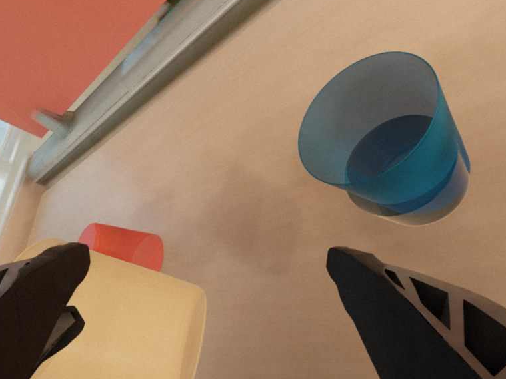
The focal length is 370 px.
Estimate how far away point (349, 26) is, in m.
0.35
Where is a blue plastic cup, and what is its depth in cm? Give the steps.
Location: (371, 103)
Opposite edges: (348, 66), (411, 226)
Apparent span = √((411 - 348)² + (226 - 66)²) = 172 px
Actual span ≈ 10.2 cm
Depth = focal length × actual span / apparent span = 370 × 10.2 / 172 = 21.9 cm
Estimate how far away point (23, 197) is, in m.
1.00
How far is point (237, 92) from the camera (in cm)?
45.1
